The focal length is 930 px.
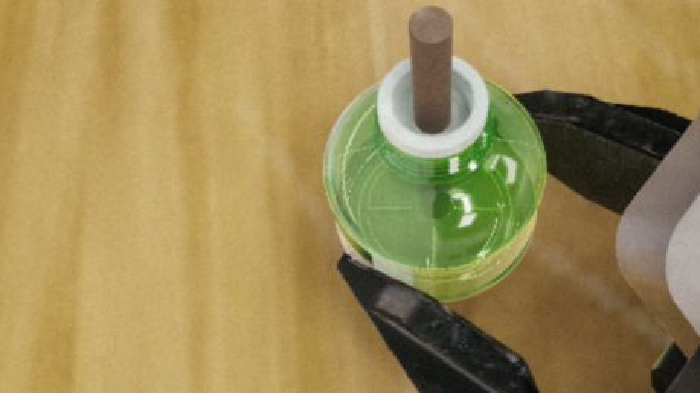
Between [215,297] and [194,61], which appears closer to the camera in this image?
[215,297]

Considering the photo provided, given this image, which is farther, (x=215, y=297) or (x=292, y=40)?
(x=292, y=40)

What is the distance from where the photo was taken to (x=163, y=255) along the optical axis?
24.4cm

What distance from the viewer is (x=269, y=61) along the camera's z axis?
265 mm

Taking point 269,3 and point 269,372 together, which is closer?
point 269,372

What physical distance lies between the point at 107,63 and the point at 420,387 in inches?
5.87

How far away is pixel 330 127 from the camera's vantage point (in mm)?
254

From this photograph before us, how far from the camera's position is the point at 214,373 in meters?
0.229

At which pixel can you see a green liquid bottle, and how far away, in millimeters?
[395, 162], 171 millimeters

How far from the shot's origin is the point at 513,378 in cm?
16.1

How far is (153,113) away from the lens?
26.2 cm

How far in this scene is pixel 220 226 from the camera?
0.245 metres

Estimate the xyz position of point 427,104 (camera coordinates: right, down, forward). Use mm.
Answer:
(13, -16, 160)

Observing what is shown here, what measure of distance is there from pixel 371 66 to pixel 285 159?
37 millimetres

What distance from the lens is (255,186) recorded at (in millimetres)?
249

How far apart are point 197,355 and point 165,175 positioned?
0.170 ft

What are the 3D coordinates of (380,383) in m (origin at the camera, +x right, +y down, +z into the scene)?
(0.007, 0.045, 0.224)

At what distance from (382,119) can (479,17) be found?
111 millimetres
